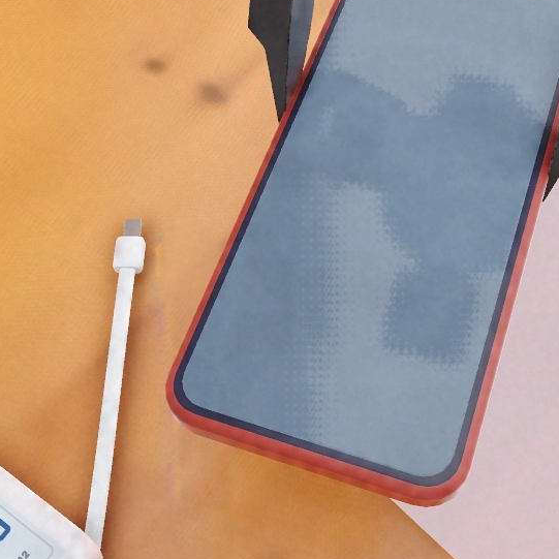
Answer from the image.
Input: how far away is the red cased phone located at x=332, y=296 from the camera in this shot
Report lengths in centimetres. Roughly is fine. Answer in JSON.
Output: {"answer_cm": 24}
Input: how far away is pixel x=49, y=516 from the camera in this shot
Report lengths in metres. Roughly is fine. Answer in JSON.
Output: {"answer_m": 0.27}
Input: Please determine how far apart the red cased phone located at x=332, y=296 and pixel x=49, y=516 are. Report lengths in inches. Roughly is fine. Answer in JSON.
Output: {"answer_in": 4}
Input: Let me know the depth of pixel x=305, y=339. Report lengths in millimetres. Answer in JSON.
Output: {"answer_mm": 230}
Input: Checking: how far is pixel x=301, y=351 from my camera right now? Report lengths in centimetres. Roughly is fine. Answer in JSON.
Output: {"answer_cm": 23}
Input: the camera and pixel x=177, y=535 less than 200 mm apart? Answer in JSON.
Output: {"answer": false}
